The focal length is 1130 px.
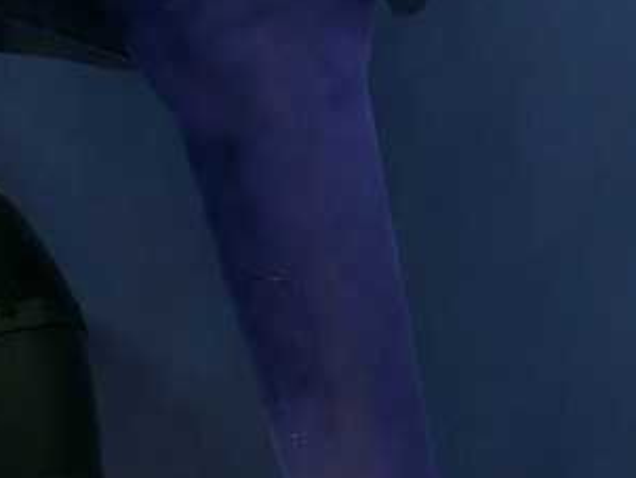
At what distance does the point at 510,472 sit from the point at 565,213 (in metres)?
0.070

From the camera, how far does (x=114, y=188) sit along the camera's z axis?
0.266m

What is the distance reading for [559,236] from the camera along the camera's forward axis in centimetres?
25.0

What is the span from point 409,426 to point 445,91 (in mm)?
75

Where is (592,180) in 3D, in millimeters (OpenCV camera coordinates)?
(58, -12, 241)

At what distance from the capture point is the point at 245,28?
0.181 metres

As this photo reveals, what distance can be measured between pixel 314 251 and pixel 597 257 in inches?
2.90

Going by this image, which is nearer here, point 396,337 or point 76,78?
point 396,337

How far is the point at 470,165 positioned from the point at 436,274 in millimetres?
29

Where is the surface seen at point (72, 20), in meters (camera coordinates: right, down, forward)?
(-0.040, -0.035, 0.184)

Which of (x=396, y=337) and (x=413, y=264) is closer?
(x=396, y=337)

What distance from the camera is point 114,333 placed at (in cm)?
28.1

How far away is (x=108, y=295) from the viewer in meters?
0.276

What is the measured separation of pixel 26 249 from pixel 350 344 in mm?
65

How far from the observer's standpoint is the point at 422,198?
0.264 metres

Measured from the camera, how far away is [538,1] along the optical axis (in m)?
0.236

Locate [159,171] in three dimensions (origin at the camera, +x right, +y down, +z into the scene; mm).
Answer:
(-37, -16, 267)

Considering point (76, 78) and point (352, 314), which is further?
point (76, 78)

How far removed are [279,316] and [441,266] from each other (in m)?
0.069

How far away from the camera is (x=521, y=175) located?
0.823 feet

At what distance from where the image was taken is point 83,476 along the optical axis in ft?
0.688
